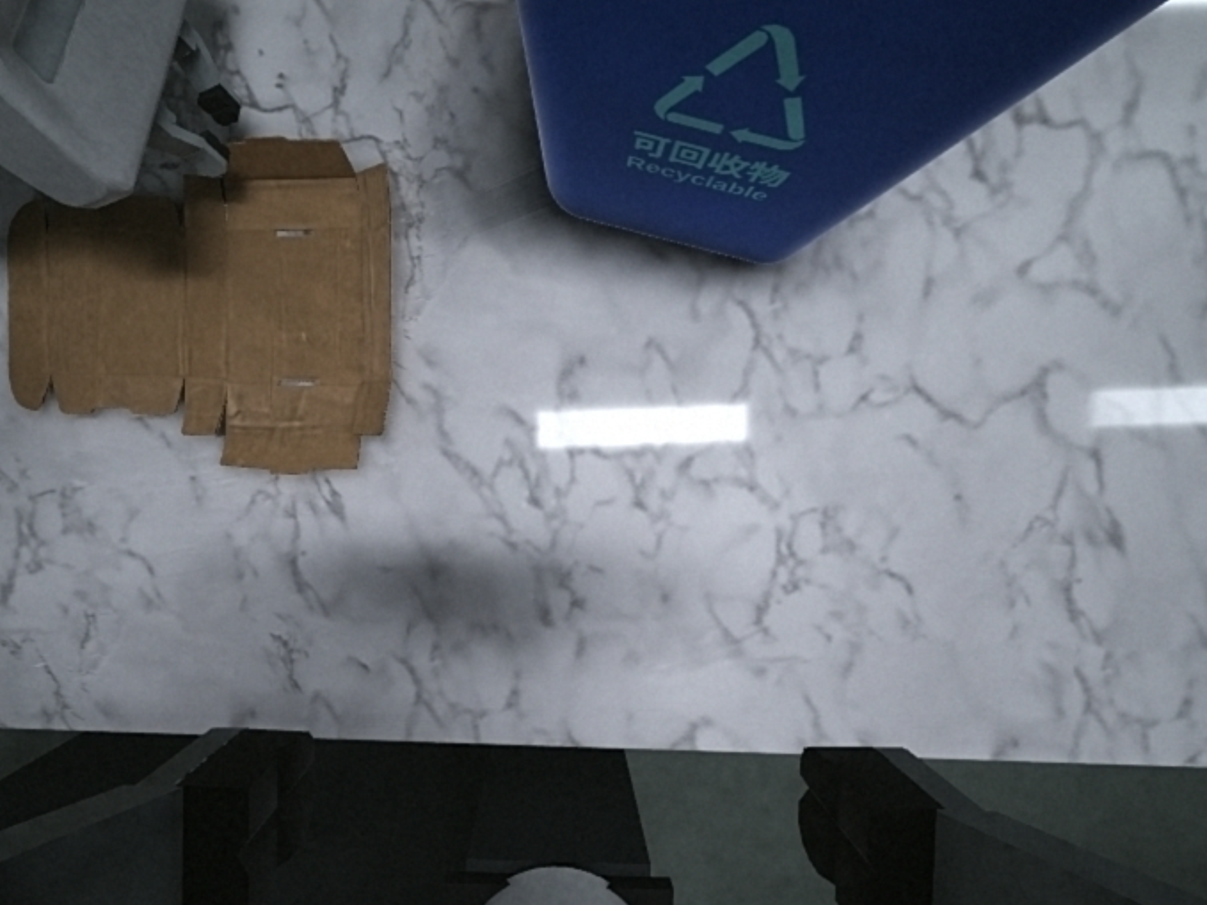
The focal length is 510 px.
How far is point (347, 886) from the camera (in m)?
0.522
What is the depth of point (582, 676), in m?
0.377
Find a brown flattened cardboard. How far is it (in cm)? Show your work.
Location: (189, 294)
Edges: (7, 304), (390, 304)
Size in pixels = 390 - 7 = 383 px
Actual size ≈ 28.2 cm
Distance from the camera = focal length × actual size / size in pixels = 510 × 28.2 / 383 = 37.6 cm
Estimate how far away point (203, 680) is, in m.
0.381
